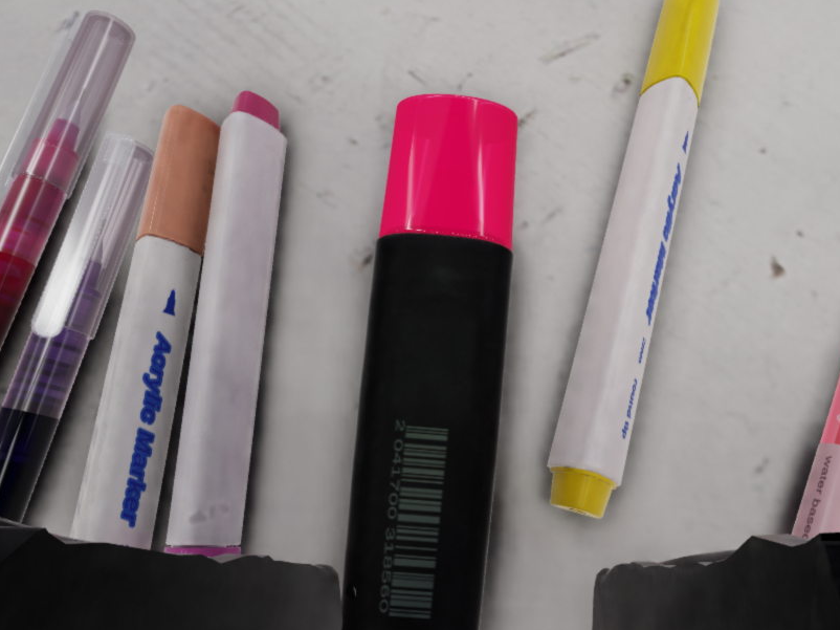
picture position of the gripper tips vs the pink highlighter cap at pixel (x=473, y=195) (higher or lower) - lower
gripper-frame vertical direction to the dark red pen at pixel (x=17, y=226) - up
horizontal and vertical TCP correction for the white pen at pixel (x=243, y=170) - left 47 mm, then up 39 mm
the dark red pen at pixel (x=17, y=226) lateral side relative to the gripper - left
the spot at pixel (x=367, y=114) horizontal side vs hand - left
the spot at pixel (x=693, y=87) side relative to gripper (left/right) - right
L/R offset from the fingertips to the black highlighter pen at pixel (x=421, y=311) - left 9 mm
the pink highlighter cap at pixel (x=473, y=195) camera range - 140 mm
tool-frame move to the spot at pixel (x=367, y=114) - left 24 mm, then up 48 mm, then forward 94 mm
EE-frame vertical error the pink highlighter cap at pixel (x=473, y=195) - up 35 mm
